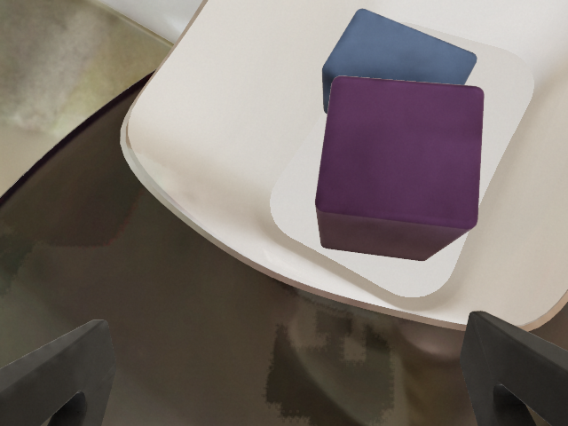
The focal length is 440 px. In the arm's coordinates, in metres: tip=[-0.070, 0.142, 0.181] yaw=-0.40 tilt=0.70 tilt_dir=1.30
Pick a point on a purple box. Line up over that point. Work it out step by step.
Purple box: pixel (414, 191)
Where the gripper would land: (314, 330)
Offset right in the image ≈ 0.043 m
Offset up in the image ≈ 0.053 m
Image right, in the arm's axes = (cos(yaw), sin(yaw)) = (cos(-0.40), sin(-0.40)) = (0.921, -0.389)
Image up, in the arm's axes = (-sin(yaw), cos(yaw)) = (0.389, 0.921)
Move = offset right × image right + offset up × image up = 0.043 × (0.921, -0.389) + 0.053 × (0.389, 0.921) = (0.060, 0.032) m
Goal = tip + move = (-0.070, 0.142) + (0.060, 0.032) = (-0.010, 0.174) m
Length of the move = √(0.060² + 0.032²) = 0.068 m
Lined up before moving (within 0.02 m)? 0.068 ≥ 0.02, so no
